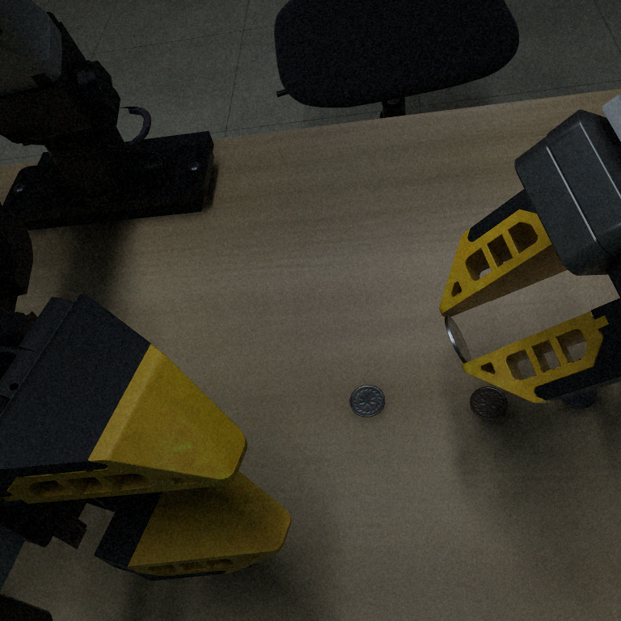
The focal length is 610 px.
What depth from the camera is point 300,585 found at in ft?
1.157

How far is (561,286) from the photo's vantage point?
0.446 meters

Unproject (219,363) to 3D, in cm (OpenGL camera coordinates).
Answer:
(-6.8, -4.0, -45.6)

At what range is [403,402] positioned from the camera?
0.411m

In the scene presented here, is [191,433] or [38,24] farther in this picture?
[38,24]

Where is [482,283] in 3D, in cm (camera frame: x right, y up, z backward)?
(7.2, 1.1, -25.5)

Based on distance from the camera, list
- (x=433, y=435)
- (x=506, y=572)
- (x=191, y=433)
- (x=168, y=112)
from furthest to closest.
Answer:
(x=168, y=112)
(x=433, y=435)
(x=506, y=572)
(x=191, y=433)

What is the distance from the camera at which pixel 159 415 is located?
0.541 feet

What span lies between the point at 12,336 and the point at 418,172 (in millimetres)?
413

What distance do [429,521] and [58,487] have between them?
9.75 inches

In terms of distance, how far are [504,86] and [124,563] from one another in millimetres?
1857

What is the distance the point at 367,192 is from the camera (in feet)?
1.771

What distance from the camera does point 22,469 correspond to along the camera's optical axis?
15.6 centimetres

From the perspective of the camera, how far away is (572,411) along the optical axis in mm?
387

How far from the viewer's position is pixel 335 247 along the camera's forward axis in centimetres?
50.7

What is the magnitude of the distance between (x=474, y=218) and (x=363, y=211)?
0.093m

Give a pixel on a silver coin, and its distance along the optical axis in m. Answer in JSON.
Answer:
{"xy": [449, 327], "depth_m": 0.269}

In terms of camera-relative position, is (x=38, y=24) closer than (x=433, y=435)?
No
